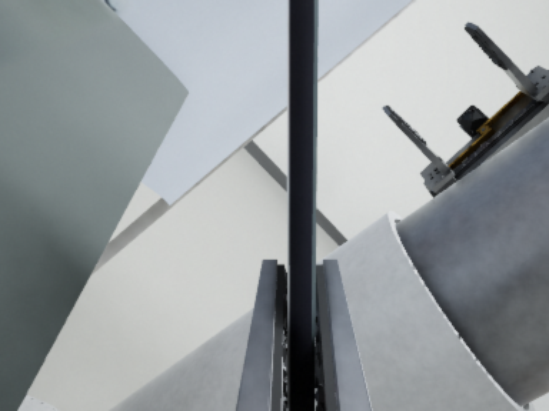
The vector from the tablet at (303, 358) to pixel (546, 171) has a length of 210 millimetres.
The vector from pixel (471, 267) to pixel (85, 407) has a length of 1092 millimetres.
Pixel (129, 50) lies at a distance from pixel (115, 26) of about 37 millimetres.
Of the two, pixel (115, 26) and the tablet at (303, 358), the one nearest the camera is the tablet at (303, 358).
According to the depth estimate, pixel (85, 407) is 1113 millimetres from the camera.
